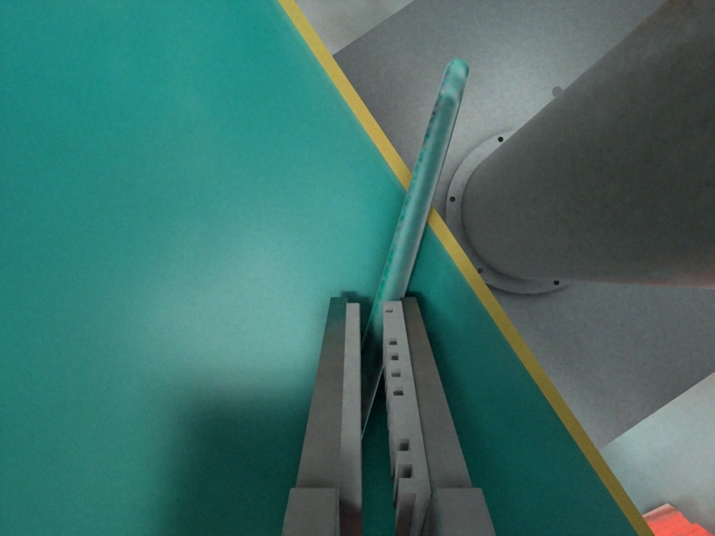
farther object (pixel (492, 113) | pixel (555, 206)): Pixel (492, 113).
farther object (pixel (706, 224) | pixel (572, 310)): Pixel (572, 310).
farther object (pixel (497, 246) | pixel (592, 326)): Pixel (592, 326).
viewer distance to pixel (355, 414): 2.5 inches.
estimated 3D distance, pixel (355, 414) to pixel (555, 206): 9.2 inches.
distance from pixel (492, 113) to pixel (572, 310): 10.0 inches.
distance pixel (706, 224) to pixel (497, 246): 8.9 inches.
